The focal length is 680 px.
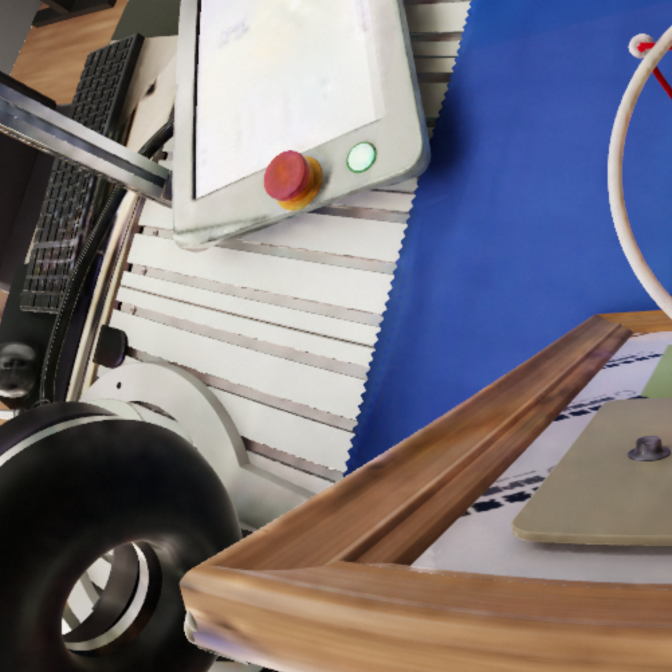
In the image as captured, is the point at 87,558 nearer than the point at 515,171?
Yes

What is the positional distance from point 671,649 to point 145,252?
65.1 cm

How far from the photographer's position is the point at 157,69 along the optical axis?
0.740m

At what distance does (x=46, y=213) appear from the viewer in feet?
2.560

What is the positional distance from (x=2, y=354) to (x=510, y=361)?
590mm

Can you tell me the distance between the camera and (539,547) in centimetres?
12.9

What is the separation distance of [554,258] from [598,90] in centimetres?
12.8

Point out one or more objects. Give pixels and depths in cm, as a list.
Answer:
- teach pendant tablet (310, 71): 53.5 cm

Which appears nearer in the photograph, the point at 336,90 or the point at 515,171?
the point at 515,171

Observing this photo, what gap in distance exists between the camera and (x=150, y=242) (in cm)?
66.8

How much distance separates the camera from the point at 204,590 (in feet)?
0.387

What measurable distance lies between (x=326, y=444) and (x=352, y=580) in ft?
1.286

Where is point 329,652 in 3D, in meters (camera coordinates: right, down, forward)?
(-0.003, 0.052, 0.104)

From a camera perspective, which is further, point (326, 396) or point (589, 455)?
point (326, 396)

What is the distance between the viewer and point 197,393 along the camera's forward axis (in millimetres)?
577

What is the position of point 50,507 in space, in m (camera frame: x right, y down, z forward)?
(-0.161, 0.096, 0.354)

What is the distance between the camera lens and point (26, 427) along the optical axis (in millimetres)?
391

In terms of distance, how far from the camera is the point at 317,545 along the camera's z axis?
13.5 centimetres
